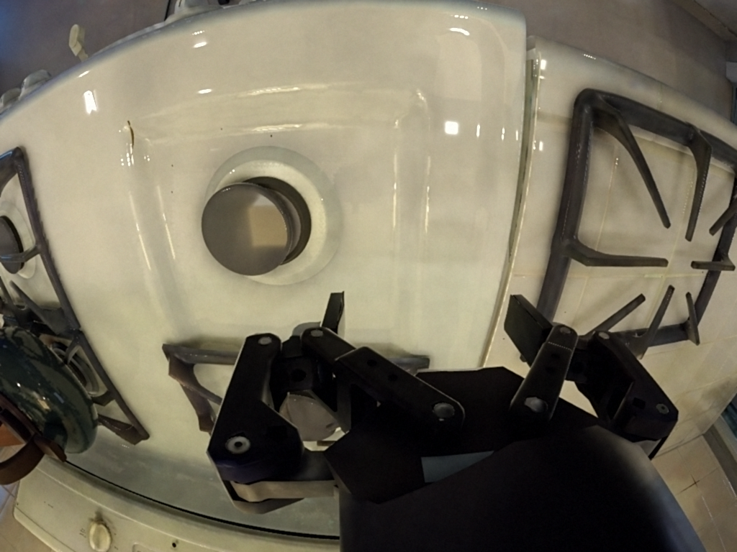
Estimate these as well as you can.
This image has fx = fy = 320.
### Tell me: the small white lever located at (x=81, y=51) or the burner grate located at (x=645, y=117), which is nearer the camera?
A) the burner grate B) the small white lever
A)

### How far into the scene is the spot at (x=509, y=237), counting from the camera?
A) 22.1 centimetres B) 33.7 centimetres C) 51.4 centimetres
A)

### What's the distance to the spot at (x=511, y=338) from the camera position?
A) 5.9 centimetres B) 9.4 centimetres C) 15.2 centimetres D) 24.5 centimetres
C)

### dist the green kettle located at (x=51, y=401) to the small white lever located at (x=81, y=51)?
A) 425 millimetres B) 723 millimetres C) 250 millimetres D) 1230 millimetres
A)

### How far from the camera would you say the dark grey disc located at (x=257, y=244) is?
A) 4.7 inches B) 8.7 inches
B)

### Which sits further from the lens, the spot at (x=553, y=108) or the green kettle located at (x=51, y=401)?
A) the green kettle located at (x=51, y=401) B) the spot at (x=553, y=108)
A)

